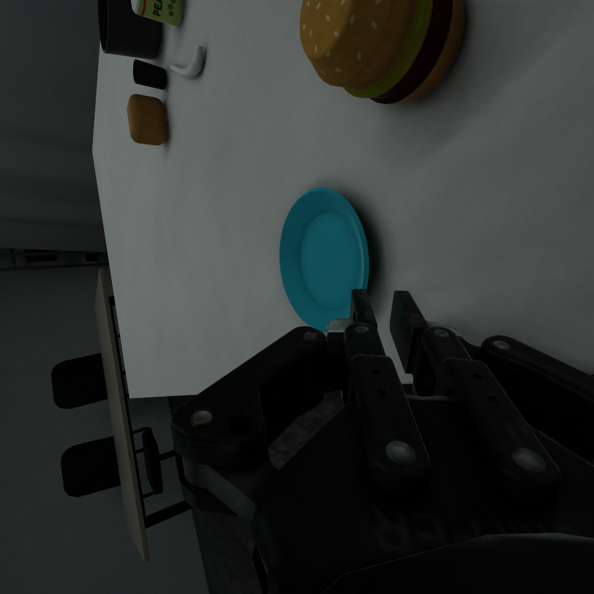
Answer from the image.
Q1. checking depth order, pixel <505, 69> or the black cup at <148, 77> nearer the camera?
A1. pixel <505, 69>

Q2. Determine whether the white curved rod at <196, 61> or the toy loaf at <151, 118> is closer to the camera.
A2. white curved rod

Q3. Depth of pixel <506, 502> from the viewer? Measure in cm. Just the number.
A3. 7.0

Q4. What's the camera's distance to pixel <293, 289>? Measure in cm. Just the number.
A4. 27.2

